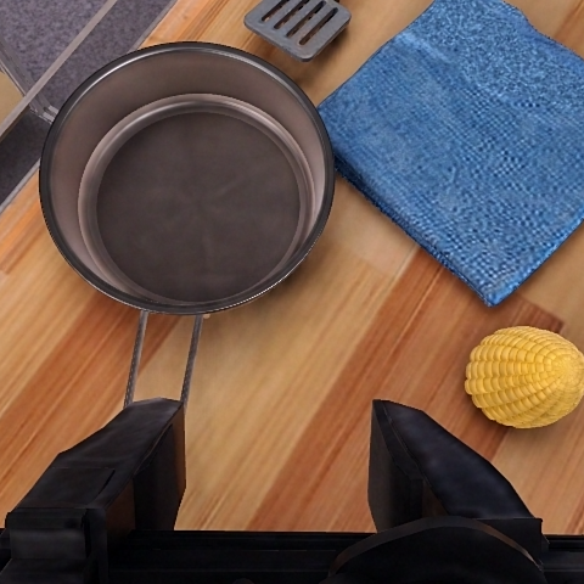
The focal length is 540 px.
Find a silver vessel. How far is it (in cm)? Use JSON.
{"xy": [228, 166], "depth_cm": 21.1}
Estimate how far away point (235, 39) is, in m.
0.226
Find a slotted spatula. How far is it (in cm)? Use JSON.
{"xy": [257, 12], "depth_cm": 21.3}
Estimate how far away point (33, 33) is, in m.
0.905
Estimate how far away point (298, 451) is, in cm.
18.9
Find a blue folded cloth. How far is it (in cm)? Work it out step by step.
Location: (464, 173)
Edges: (396, 35), (582, 221)
Span in the image = sqrt((582 - 396)^2 + (221 - 35)^2) = 263 px
True span ≈ 10.4 cm
Depth = focal length * true span / span in the image = 540 * 10.4 / 263 = 21.4 cm
